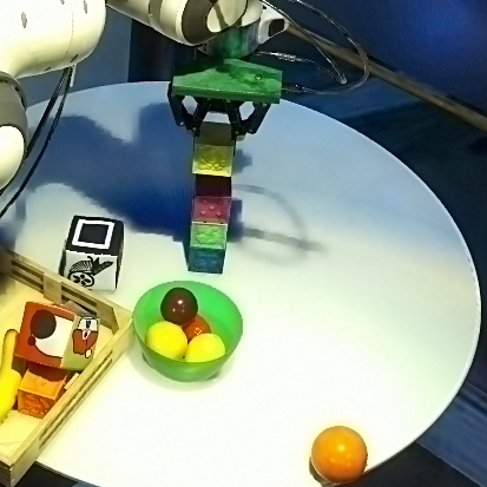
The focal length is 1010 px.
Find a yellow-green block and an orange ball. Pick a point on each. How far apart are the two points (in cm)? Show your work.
Yellow-green block: at (219, 162), depth ≈ 140.3 cm
Orange ball: at (331, 455), depth ≈ 127.8 cm
Offset in the image plane ≈ 39.7 cm
Depth offset = 140.3 − 127.8 = 12.5 cm
Straight-line distance = √(offset in the image plane² + depth offset²) = √(39.7² + 12.5²) = 41.6 cm
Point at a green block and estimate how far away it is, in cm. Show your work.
Position in the image: (210, 236)
Opposite edges: (190, 229), (226, 232)
Size in pixels = √((226 − 190)² + (232 − 229)²) = 36 px
True size ≈ 5.5 cm
Depth = focal length × true size ÷ size in pixels = 1010 × 5.5 ÷ 36 = 154.3 cm
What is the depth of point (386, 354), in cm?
148.5
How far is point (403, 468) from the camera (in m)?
2.592
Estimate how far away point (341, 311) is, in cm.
154.3
